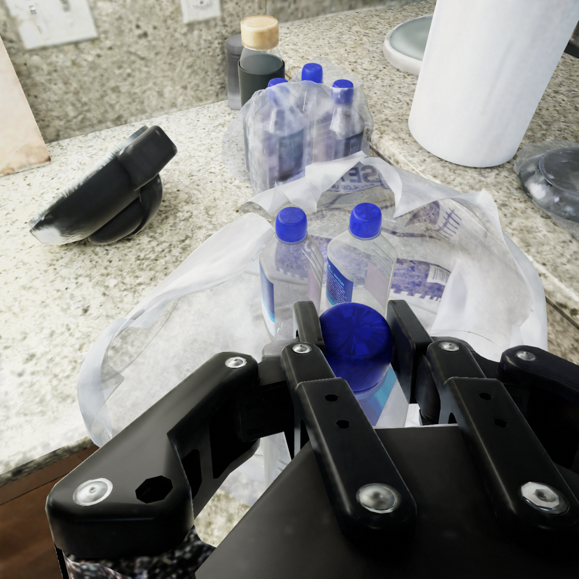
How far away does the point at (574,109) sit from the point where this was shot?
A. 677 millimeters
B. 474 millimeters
A
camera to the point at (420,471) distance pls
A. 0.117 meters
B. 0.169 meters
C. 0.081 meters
C
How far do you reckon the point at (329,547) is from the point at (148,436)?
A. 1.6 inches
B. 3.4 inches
A
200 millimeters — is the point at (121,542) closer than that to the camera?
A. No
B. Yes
B
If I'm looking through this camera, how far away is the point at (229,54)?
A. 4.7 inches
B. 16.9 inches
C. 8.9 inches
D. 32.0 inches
D
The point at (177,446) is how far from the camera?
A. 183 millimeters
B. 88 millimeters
B
